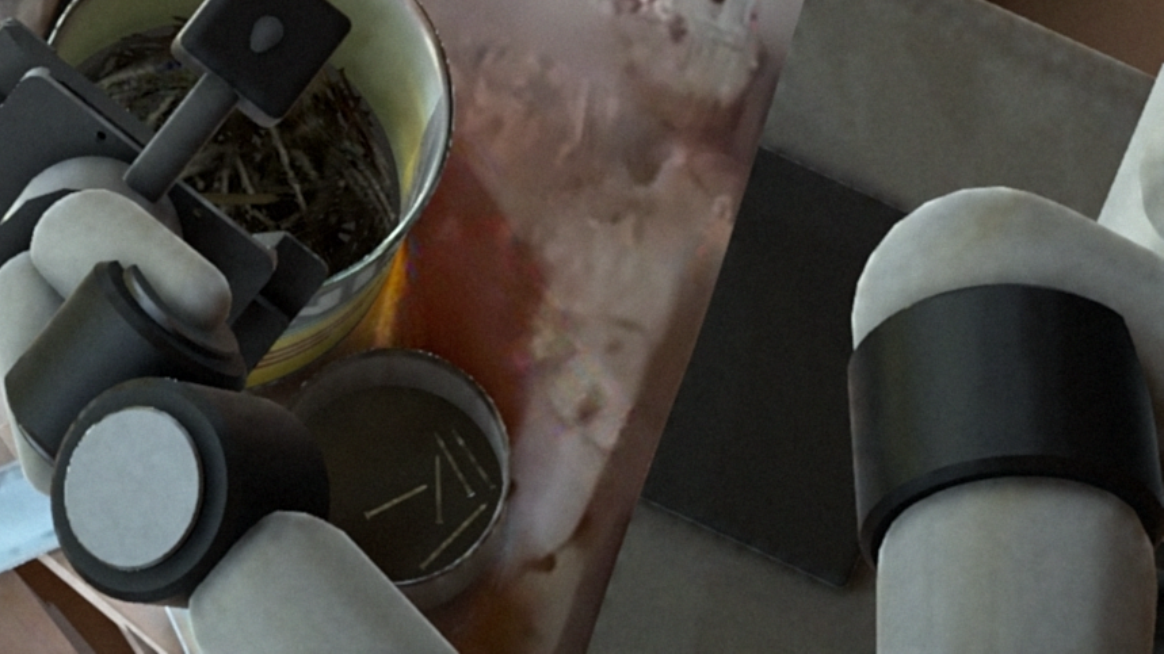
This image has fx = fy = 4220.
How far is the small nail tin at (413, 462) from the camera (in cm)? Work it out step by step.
True size: about 10.2 cm
Endpoints: (318, 371), (497, 544)
Apparent size = sqrt((497 - 318)^2 + (544 - 371)^2) = 249 px
Depth = focal length * true size / apparent size = 4220 * 10.2 / 249 = 172.9 cm
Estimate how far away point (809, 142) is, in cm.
226.8
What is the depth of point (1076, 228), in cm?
124.0
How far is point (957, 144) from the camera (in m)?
2.273
